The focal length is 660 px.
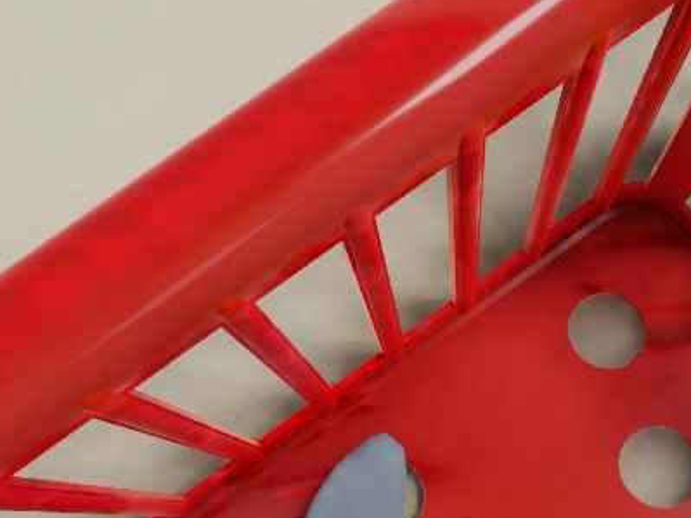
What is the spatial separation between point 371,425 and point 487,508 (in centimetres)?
2.5

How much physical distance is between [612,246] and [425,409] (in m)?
0.047

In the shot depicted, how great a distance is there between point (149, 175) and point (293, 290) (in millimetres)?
67

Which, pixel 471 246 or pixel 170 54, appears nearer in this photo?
pixel 471 246

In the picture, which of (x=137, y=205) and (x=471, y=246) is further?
(x=471, y=246)

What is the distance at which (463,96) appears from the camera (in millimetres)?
66

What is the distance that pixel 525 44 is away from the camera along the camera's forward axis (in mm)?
67

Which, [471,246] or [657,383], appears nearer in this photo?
[471,246]

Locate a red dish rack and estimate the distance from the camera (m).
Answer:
(501,456), 0.114 m

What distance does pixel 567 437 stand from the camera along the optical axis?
115 mm

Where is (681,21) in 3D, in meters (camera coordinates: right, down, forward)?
(0.039, -0.027, 0.082)

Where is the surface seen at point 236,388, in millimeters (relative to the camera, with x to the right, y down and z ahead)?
(-21, 25, 125)

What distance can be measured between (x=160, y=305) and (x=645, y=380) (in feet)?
0.301

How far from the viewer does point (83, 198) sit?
14.0 cm

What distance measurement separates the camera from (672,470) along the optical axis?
0.373 feet

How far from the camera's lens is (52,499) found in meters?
0.075

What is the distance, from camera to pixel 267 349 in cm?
7.9

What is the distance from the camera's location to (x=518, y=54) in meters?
0.067
